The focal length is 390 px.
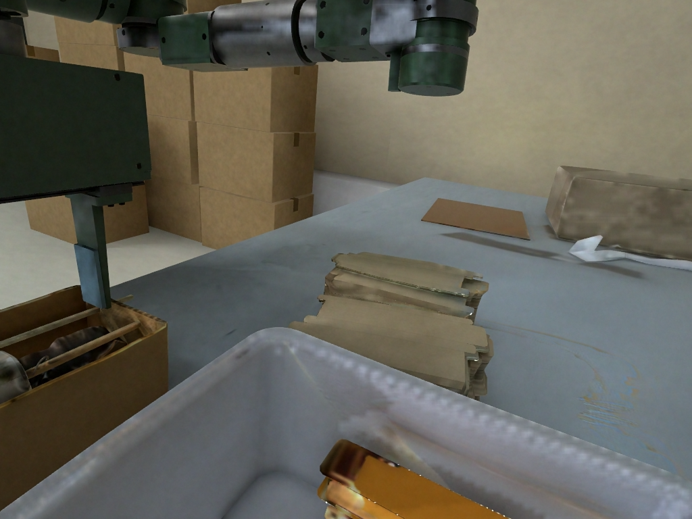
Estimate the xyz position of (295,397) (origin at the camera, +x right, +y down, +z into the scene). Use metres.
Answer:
(-0.031, 0.086, 0.240)

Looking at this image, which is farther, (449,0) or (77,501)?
(449,0)

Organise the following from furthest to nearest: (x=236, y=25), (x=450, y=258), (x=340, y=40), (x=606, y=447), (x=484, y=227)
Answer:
1. (x=484, y=227)
2. (x=450, y=258)
3. (x=236, y=25)
4. (x=340, y=40)
5. (x=606, y=447)

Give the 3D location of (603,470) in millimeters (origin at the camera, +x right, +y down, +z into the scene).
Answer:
(115, 94, 172)

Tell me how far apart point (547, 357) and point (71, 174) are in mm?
455

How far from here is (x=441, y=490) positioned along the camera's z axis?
0.19 metres

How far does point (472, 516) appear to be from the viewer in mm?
179

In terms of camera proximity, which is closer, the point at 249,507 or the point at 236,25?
the point at 249,507

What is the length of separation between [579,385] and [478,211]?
73.6cm

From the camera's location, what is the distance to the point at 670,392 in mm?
380

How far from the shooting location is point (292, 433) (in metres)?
0.24

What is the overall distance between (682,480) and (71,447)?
32.0cm

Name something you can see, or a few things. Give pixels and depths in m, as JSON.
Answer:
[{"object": "pale narrow rods", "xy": [59, 323], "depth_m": 0.283}, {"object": "white strip", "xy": [583, 249], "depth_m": 0.787}, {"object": "brown board", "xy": [501, 226], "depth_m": 0.918}]

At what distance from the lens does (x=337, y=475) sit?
0.632 ft

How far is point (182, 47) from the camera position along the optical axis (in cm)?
46.1

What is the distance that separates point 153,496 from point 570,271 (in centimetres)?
70.9

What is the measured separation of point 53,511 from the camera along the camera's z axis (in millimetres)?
132

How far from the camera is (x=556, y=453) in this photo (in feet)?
0.59
